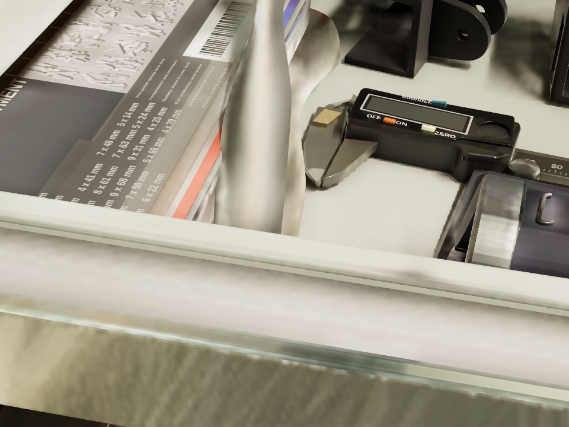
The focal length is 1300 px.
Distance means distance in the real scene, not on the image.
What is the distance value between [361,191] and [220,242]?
14.9 cm

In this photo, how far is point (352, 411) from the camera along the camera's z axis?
316mm

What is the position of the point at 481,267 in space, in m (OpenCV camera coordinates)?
(0.047, 0.013, 0.313)

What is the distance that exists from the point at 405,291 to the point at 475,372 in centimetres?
2.6

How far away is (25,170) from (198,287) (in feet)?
0.292

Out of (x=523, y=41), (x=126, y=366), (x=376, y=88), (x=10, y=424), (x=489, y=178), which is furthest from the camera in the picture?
(x=523, y=41)

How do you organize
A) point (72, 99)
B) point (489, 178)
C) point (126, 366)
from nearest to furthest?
1. point (126, 366)
2. point (489, 178)
3. point (72, 99)

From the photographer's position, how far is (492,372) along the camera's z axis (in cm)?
32.6

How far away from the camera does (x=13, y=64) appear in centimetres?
45.4

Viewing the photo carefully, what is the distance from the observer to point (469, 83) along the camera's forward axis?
542 millimetres

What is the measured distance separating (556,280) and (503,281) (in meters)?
0.013

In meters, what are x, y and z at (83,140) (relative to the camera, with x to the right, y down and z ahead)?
(-0.063, -0.023, 0.410)

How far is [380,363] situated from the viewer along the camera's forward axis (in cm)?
31.2

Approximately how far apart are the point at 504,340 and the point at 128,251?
96 mm

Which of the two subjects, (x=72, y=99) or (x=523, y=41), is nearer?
(x=72, y=99)

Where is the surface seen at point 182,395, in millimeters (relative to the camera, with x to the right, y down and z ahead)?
(-25, 45, 324)

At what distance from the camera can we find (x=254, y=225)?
37.5 centimetres

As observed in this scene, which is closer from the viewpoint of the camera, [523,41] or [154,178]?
[154,178]

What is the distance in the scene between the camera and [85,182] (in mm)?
388

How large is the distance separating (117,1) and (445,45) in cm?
14.0

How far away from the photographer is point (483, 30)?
1.772 feet

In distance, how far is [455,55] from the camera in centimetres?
55.0
